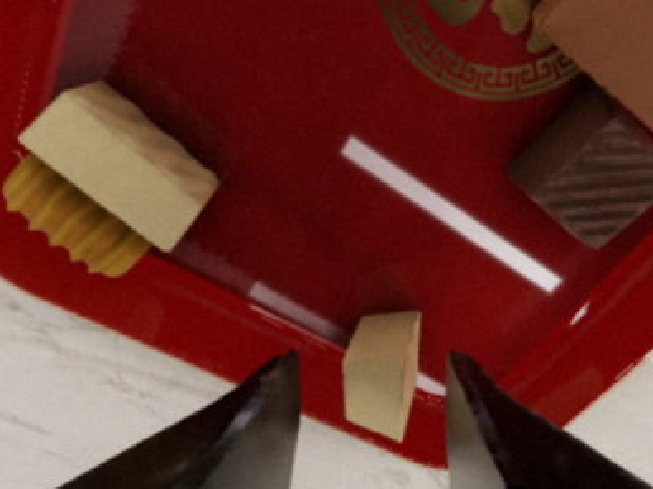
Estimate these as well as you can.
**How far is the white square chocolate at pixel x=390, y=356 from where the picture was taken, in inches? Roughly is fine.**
5 in, roughly.

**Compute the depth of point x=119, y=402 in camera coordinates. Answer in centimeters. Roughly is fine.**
Point x=119, y=402 sits about 19 cm away.

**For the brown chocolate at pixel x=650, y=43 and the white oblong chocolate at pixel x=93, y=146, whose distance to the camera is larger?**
The white oblong chocolate is the more distant one.

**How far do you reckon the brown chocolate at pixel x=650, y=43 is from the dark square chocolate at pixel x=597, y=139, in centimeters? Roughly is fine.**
About 2 cm apart.

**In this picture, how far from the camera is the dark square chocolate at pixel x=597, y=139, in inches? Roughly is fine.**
The camera is 4 in from the dark square chocolate at pixel x=597, y=139.

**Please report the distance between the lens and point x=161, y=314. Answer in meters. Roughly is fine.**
Approximately 0.15 m.

